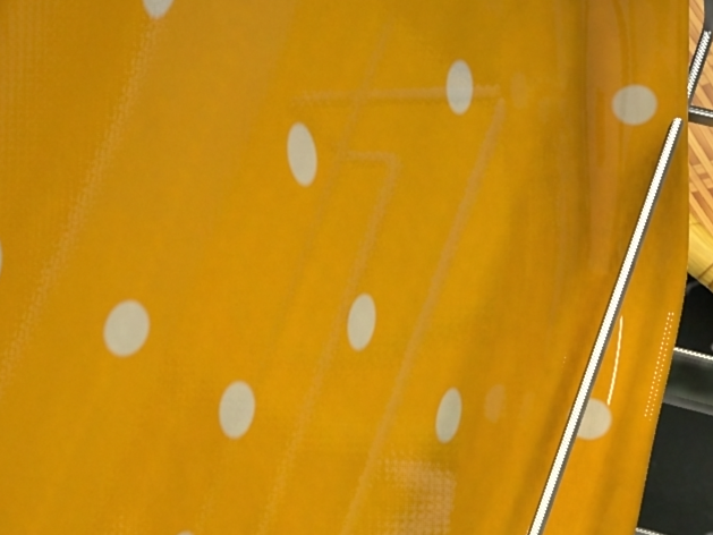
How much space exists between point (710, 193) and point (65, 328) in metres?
0.48

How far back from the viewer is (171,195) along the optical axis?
36.7 centimetres

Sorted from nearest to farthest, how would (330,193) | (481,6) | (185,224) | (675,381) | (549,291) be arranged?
1. (185,224)
2. (330,193)
3. (481,6)
4. (549,291)
5. (675,381)

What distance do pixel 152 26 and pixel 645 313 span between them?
0.13 meters

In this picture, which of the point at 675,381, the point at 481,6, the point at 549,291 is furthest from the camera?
the point at 675,381

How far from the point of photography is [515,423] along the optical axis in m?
0.46

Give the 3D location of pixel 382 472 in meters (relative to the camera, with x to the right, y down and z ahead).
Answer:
(0.004, 0.029, 0.424)

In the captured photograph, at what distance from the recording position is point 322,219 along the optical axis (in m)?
0.40

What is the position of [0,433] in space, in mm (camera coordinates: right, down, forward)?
(-40, 19, 344)

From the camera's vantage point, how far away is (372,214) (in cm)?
41.1

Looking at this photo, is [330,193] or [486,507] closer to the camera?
[330,193]

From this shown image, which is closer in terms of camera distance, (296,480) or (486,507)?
(296,480)

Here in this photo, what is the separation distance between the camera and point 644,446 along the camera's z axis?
46.4cm

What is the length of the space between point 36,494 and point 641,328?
5.57 inches

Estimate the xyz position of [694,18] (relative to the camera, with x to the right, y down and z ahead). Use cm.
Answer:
(9.4, -6.9, 84.3)

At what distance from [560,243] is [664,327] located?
0.071 feet

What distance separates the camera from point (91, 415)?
0.36 m

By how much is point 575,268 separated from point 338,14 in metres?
0.09

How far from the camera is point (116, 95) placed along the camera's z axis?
35.5 cm

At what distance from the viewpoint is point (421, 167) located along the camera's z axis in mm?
422

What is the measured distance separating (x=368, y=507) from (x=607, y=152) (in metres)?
0.07

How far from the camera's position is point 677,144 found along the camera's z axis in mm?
461

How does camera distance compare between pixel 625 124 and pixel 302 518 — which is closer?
pixel 302 518
